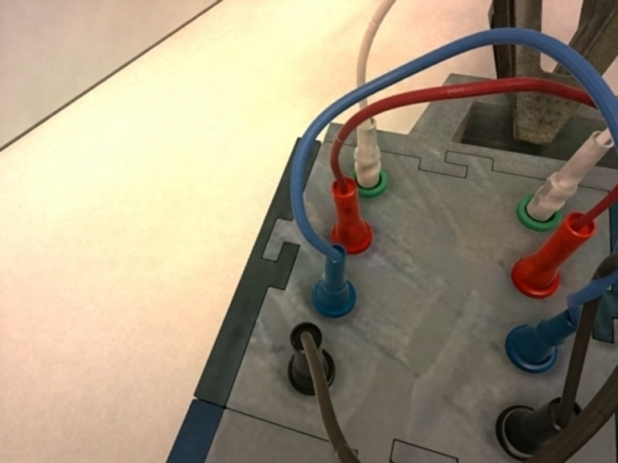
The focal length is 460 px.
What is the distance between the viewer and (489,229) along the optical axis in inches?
5.86

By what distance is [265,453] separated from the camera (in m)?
0.120

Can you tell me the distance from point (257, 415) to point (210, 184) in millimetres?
171

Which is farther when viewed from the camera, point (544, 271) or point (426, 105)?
point (426, 105)

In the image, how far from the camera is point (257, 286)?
145 millimetres

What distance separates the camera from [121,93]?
0.319 metres

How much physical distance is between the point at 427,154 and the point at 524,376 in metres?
0.081

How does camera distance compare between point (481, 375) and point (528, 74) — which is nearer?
point (481, 375)

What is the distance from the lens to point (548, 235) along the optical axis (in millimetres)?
146

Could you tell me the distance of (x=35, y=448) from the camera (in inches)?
7.91

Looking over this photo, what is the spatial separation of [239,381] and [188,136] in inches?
7.90

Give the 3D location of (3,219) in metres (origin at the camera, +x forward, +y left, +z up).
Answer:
(0.269, 0.179, 0.007)

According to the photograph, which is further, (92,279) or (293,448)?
(92,279)

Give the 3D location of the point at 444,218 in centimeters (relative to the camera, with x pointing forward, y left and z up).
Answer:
(15.3, -4.5, 0.4)

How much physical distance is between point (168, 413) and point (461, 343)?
13.8cm

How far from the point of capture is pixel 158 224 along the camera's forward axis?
25.8 cm

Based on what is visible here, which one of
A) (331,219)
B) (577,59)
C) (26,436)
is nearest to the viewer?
(577,59)

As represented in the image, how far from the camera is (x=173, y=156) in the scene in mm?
284

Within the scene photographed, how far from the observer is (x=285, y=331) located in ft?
0.447

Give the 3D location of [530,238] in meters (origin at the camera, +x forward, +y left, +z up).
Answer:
(0.146, -0.071, -0.002)

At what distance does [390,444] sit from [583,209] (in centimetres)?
9.8

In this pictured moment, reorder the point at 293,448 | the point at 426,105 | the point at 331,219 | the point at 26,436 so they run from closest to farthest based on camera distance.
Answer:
the point at 293,448, the point at 331,219, the point at 26,436, the point at 426,105

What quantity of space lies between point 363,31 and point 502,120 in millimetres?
185
